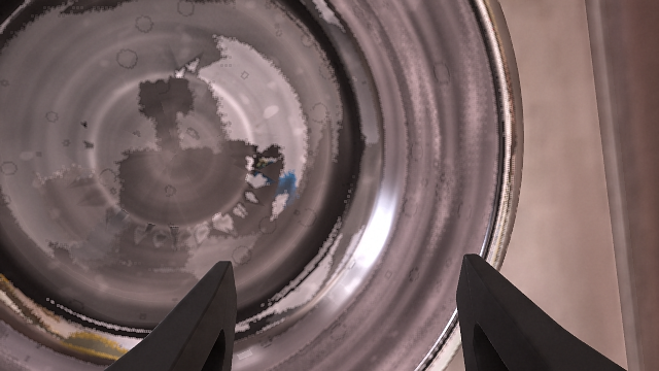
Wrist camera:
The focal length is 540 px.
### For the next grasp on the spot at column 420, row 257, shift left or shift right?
Right

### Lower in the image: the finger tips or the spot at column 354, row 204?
The finger tips

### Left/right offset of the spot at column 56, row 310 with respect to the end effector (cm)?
9.9 centimetres to the left

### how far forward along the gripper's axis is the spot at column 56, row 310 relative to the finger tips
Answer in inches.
About 1.5 inches

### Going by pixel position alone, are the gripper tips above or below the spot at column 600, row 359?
Above

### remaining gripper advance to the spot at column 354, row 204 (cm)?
About 8.0 centimetres

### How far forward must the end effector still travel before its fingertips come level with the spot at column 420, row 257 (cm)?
About 5.3 centimetres

